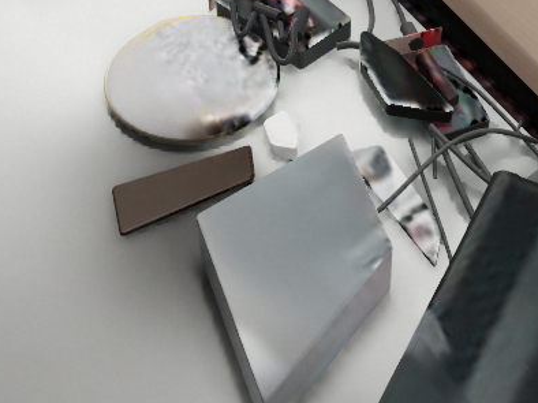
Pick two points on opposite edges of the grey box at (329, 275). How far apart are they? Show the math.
Actual size ≈ 12.1 cm
Endpoints: (224, 322), (393, 247)
Size in the image = √((393 − 224)² + (322 − 247)²) = 185 px
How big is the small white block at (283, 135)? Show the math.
Actual size ≈ 2.7 cm
Endpoints: (263, 135), (300, 135)
Size in the image = 300 − 263 = 37 px
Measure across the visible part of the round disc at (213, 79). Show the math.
Actual size ≈ 13.5 cm
Endpoints: (104, 79), (279, 79)
Size in the image = 279 − 104 = 175 px
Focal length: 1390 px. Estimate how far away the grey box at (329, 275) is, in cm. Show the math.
Depth = focal length × actual size ÷ size in the image = 1390 × 12.1 ÷ 185 = 90.9 cm
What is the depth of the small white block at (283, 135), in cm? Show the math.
Depth = focal length × actual size ÷ size in the image = 1390 × 2.7 ÷ 37 = 101.4 cm
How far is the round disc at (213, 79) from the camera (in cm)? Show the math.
Depth = focal length × actual size ÷ size in the image = 1390 × 13.5 ÷ 175 = 107.2 cm
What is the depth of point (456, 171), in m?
1.01
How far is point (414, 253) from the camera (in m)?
0.97
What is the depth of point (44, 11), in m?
1.14
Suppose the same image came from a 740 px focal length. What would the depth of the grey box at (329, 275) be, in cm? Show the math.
Depth = focal length × actual size ÷ size in the image = 740 × 12.1 ÷ 185 = 48.4 cm
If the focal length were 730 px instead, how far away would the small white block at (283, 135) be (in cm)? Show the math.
Depth = focal length × actual size ÷ size in the image = 730 × 2.7 ÷ 37 = 53.3 cm
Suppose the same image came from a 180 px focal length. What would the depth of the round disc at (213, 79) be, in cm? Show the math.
Depth = focal length × actual size ÷ size in the image = 180 × 13.5 ÷ 175 = 13.9 cm
